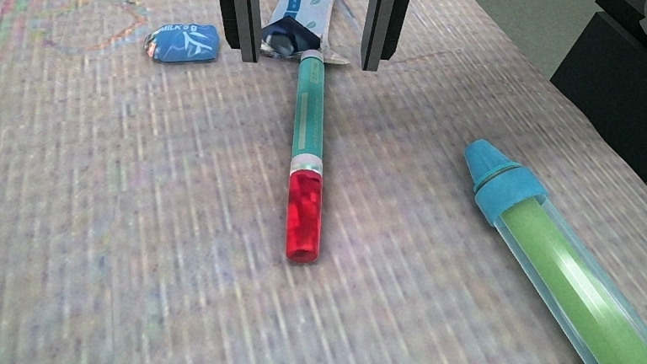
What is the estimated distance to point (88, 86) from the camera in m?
0.254

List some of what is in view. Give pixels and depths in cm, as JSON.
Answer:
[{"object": "small blue packet", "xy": [187, 45], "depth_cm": 27.1}]

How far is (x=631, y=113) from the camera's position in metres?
0.342

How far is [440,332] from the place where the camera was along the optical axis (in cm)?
18.1

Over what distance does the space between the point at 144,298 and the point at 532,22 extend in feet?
6.146

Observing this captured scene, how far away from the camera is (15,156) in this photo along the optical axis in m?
0.219

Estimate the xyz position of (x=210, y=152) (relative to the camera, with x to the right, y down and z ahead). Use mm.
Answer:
(-65, -17, 231)

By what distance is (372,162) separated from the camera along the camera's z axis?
0.773ft

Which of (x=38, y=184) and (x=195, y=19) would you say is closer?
(x=38, y=184)

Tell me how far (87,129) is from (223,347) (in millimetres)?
153

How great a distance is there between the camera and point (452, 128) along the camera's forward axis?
256mm

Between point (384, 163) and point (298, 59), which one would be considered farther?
point (298, 59)

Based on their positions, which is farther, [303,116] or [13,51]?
[13,51]

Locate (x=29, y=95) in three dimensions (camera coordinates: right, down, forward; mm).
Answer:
(-181, -53, 246)

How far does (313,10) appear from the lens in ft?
1.008

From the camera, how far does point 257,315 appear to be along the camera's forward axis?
18.0 centimetres

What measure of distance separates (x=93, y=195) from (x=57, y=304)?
58 millimetres

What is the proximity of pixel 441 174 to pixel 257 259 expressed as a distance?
0.116 meters
